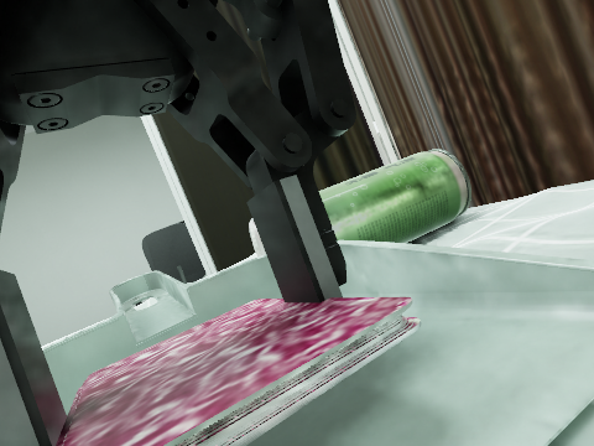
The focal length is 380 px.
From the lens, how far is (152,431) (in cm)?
5.2

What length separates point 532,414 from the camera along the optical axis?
0.06m

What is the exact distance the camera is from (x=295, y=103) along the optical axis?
0.12 metres

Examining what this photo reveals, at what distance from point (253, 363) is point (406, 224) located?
19.4 centimetres

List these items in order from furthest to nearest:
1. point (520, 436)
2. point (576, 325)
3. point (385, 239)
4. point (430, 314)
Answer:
1. point (385, 239)
2. point (430, 314)
3. point (576, 325)
4. point (520, 436)

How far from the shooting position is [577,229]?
0.14 meters

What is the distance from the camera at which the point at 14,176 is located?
0.09 m

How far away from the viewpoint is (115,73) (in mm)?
84

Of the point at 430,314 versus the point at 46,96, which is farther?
the point at 430,314

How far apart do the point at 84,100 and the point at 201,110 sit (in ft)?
0.09

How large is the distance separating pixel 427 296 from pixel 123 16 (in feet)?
0.35

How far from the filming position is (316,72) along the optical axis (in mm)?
105

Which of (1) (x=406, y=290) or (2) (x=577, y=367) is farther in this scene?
(1) (x=406, y=290)

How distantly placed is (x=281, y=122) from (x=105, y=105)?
44 millimetres

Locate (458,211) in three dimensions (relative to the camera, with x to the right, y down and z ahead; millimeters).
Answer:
(111, -8, 260)

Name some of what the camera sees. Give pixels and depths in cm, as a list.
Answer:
- pink patterned rectangular block [151,389]: 7.3 cm

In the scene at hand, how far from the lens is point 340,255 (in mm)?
103

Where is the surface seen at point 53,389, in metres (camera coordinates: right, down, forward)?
(-0.052, 0.036, 0.084)
